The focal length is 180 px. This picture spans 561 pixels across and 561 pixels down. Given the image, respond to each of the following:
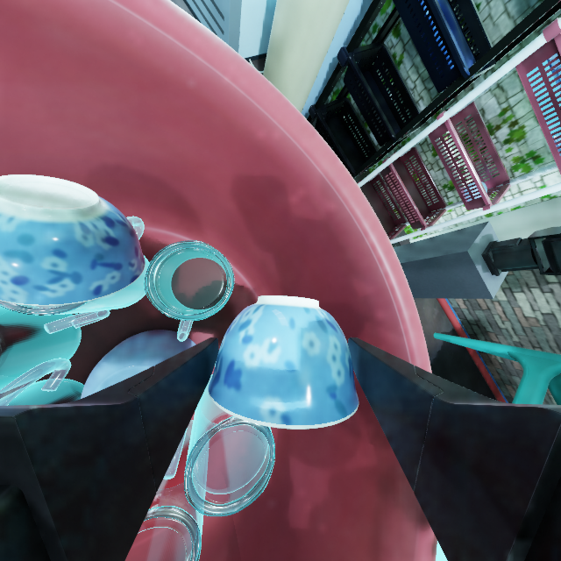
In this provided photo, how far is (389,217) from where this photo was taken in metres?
1.284

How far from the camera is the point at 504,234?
95.0 cm

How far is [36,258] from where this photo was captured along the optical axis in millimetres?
88

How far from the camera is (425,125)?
0.929 m

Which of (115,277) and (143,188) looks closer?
(115,277)

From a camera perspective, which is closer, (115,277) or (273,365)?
(273,365)

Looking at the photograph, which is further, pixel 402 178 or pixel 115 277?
pixel 402 178

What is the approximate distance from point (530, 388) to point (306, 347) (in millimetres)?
1464

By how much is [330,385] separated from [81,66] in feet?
0.604

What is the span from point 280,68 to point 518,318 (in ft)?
6.697

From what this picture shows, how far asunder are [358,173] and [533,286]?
1176 mm

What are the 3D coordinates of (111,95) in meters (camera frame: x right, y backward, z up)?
(-0.089, -0.093, 0.098)

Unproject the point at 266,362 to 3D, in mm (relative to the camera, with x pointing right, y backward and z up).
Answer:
(-6, -71, -33)

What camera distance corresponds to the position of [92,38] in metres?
0.076

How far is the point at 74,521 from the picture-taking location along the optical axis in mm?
37

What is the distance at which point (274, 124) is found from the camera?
0.087 meters

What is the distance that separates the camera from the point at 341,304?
0.433 feet

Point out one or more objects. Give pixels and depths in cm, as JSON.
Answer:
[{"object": "black rack", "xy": [379, 109], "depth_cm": 78.6}, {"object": "blue patterned bowl", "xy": [303, 387], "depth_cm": 6.7}, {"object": "cup", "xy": [176, 285], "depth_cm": 13.0}]
